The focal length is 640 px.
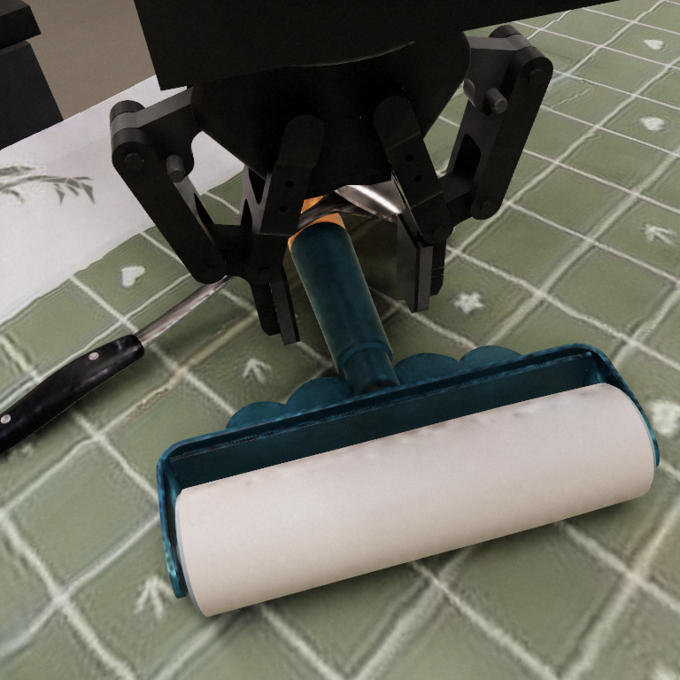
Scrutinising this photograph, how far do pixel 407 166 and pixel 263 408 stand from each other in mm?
112

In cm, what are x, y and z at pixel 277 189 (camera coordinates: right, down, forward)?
(-1.9, -4.6, 19.7)

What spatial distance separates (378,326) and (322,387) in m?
0.036

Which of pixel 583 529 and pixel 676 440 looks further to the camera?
pixel 676 440

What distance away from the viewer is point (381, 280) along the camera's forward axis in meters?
0.329

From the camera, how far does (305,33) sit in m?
0.105

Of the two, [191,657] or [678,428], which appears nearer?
[191,657]

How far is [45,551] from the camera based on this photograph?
0.816 ft

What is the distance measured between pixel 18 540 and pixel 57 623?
0.133 ft

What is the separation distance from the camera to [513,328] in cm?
30.2

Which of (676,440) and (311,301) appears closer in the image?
(676,440)

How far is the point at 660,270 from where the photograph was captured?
31.8 cm

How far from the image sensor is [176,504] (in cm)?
21.3

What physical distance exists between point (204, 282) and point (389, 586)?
126 mm

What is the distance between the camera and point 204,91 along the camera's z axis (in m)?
0.177

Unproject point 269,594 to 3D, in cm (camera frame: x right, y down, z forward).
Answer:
(-2.3, 8.2, 20.9)

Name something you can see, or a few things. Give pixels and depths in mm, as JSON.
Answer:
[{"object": "lint roller", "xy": [275, 488], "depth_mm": 210}, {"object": "ladle", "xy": [38, 404], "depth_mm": 276}]

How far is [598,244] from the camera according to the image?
1.090ft
